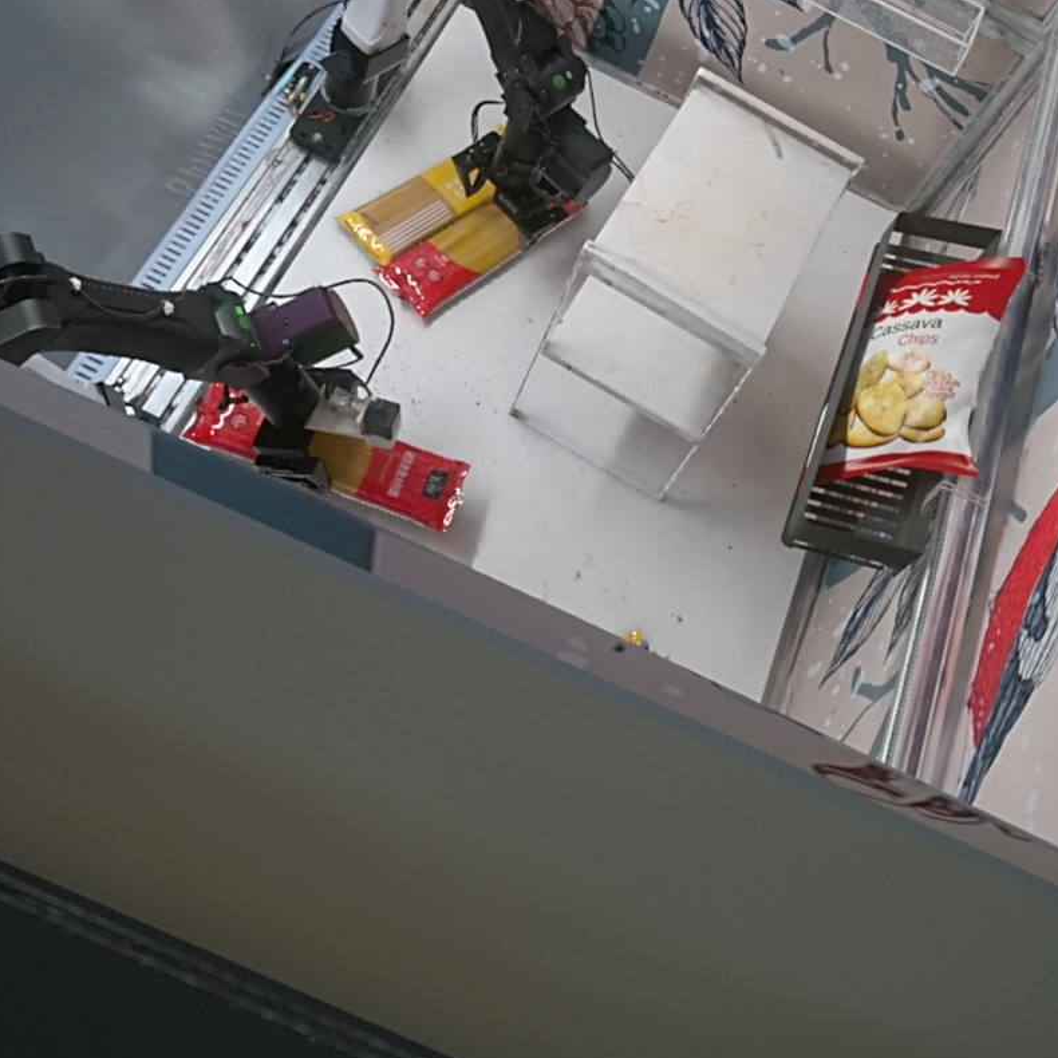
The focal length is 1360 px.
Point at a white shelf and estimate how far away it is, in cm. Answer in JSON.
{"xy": [749, 193], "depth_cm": 142.8}
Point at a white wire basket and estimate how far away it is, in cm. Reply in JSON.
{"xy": [970, 31], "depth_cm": 167.8}
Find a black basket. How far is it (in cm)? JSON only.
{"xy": [924, 493], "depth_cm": 123.9}
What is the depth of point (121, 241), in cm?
157.3
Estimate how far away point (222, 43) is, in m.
1.760
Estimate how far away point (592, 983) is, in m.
0.836
